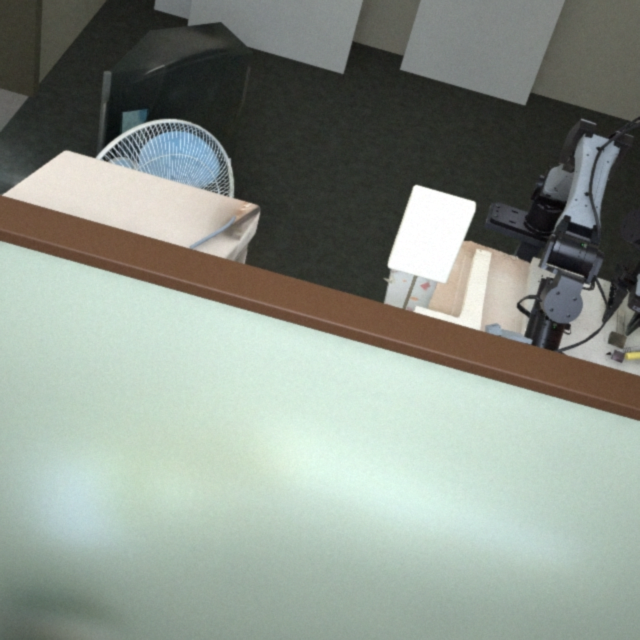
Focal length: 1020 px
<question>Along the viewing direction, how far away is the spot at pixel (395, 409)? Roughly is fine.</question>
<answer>Roughly 1.3 metres</answer>
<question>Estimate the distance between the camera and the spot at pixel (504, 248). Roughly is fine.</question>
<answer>Roughly 3.2 metres</answer>
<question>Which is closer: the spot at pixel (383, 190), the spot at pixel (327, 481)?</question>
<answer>The spot at pixel (327, 481)</answer>
